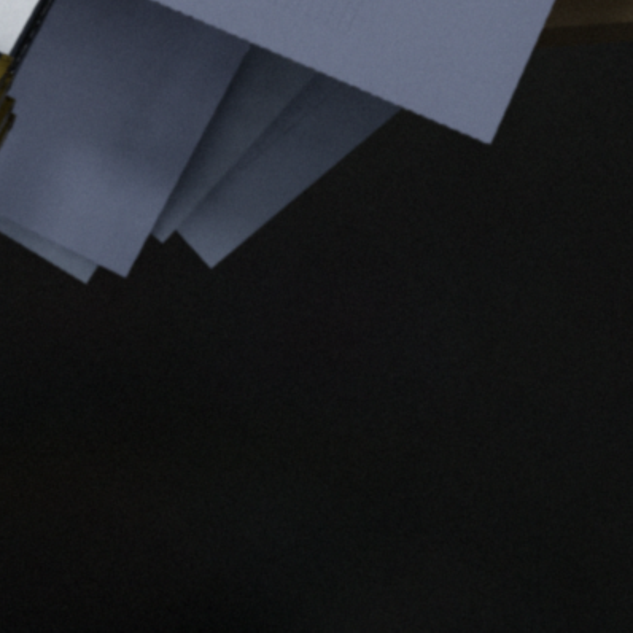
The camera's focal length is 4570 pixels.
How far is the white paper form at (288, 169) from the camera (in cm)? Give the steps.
Physical span ≈ 2.8 cm
Edge pixels: (259, 135), (305, 189)
Span in pixels = √((305 − 259)² + (189 − 135)²) = 71 px
Distance from the camera = focal length × physical span / span in pixels = 4570 × 2.8 / 71 = 180.2 cm
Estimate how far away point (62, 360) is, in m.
2.548
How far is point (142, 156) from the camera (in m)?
1.811
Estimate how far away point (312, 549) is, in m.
2.514
